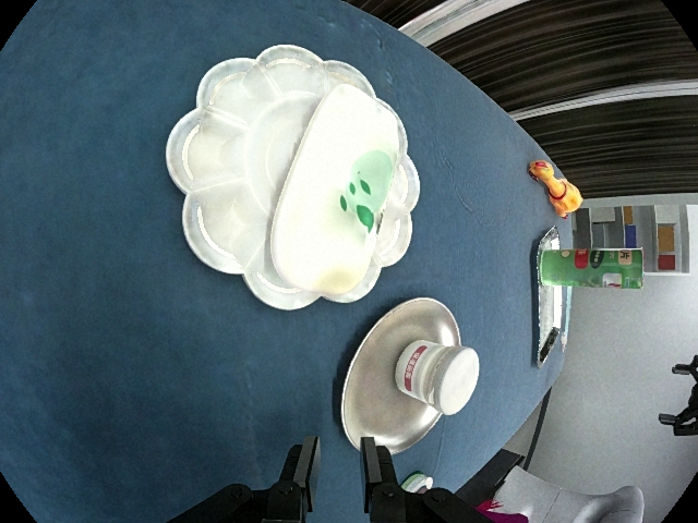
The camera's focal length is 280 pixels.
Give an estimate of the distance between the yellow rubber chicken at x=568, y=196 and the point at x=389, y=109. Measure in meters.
Around 0.495 meters.
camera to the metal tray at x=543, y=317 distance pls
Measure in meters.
Around 0.456 meters.
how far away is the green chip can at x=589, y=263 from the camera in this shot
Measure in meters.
Around 0.348 meters.
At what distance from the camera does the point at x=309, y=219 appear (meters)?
Around 0.127 meters.
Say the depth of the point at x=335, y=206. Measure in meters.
Around 0.134 meters.
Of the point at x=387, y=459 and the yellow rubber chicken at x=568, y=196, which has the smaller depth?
The point at x=387, y=459.
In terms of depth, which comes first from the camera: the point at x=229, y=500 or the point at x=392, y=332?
The point at x=229, y=500.
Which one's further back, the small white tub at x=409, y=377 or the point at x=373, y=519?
The small white tub at x=409, y=377.
